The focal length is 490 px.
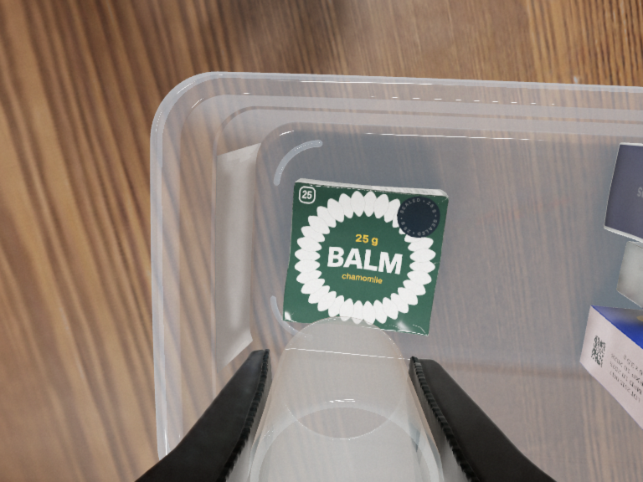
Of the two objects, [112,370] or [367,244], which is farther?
[112,370]

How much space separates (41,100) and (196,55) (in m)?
0.078

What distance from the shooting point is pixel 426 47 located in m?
0.217

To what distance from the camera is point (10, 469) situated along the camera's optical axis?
10.85 inches

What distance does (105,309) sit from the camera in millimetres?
252

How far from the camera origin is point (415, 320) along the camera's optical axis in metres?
0.213

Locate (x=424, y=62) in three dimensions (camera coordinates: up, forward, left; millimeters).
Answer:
(79, 218, -46)

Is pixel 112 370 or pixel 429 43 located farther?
pixel 112 370

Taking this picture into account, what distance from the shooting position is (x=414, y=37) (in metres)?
0.216

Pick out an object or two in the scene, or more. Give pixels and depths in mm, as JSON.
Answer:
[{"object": "small dark green box", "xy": [391, 285], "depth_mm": 210}]

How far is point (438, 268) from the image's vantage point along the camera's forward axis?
0.209 meters

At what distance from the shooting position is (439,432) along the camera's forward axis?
7.1cm

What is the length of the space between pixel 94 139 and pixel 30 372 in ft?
0.429

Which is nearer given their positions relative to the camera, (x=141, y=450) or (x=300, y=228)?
(x=300, y=228)

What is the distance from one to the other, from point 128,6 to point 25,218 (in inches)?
4.53

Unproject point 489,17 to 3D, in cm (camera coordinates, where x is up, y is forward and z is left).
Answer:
(9.7, 21.3, -7.3)

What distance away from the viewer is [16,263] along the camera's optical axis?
251 millimetres

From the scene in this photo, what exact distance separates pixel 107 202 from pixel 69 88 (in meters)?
0.055
